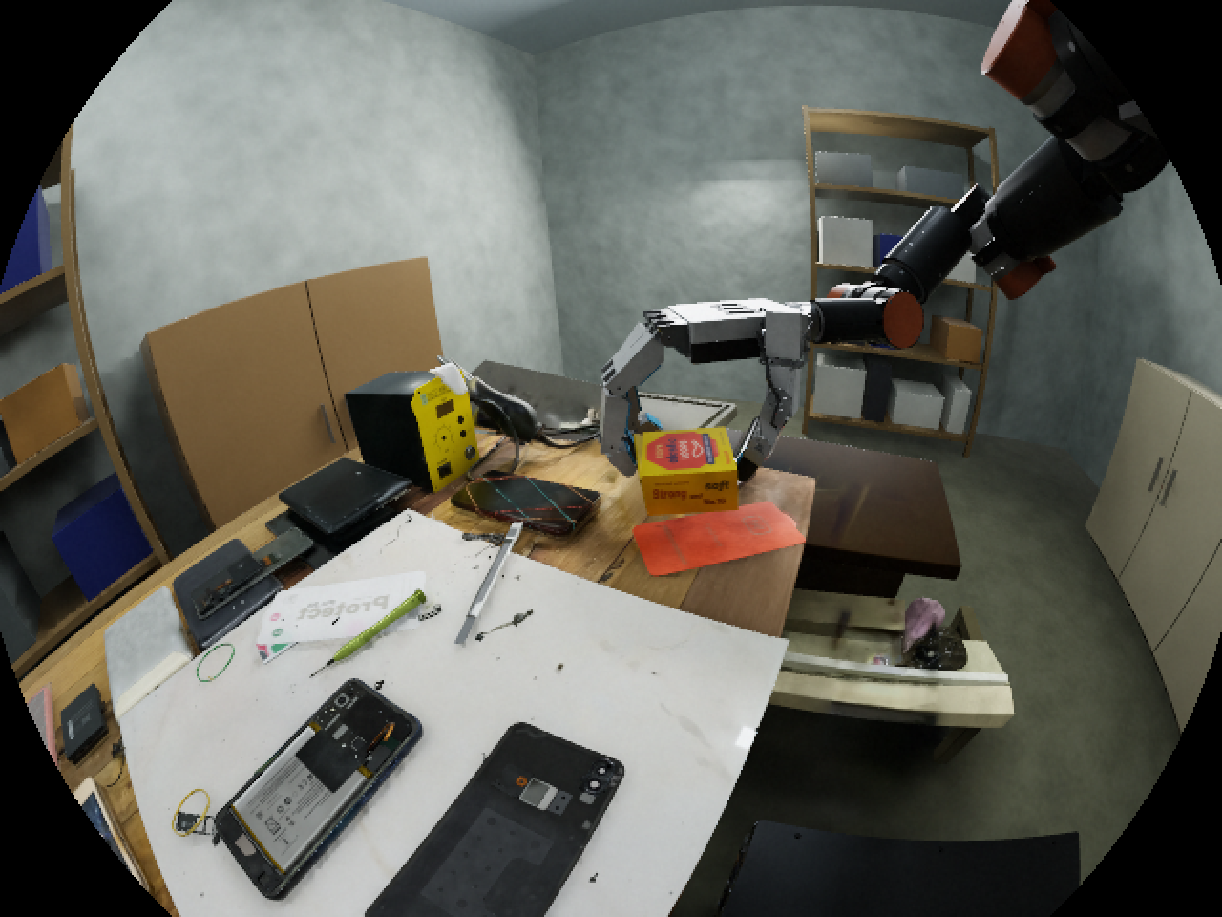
Please work out how wide the yellow rubber band box seen at (680, 455) is. Answer in mm.
approx. 85 mm
The large white board seen at (577, 667) from the orange card seen at (722, 539), distance, in mm?
approx. 191 mm
Given the black phone back cover seen at (539, 807) and the large white board seen at (577, 667), return the one farther from the camera.
the large white board
